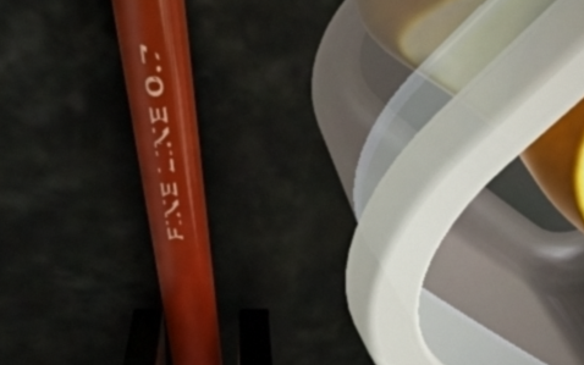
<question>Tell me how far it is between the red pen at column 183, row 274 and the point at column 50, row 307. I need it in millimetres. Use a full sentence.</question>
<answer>Going straight from the red pen at column 183, row 274 to the point at column 50, row 307 covers 36 mm.</answer>
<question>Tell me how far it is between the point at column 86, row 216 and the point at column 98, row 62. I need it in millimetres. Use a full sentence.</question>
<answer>Going straight from the point at column 86, row 216 to the point at column 98, row 62 covers 37 mm.</answer>
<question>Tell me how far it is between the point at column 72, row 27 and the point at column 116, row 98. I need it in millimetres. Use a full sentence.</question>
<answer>Going straight from the point at column 72, row 27 to the point at column 116, row 98 covers 17 mm.</answer>
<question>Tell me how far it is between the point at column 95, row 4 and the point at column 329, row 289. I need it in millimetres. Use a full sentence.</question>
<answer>Going straight from the point at column 95, row 4 to the point at column 329, row 289 covers 95 mm.</answer>
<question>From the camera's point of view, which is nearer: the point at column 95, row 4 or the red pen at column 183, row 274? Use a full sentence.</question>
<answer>The point at column 95, row 4 and the red pen at column 183, row 274 differ in depth, and the closer of them is the point at column 95, row 4.</answer>
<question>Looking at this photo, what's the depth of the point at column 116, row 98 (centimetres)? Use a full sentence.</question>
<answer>The estimated depth of the point at column 116, row 98 from the camera is 13.3 cm.</answer>
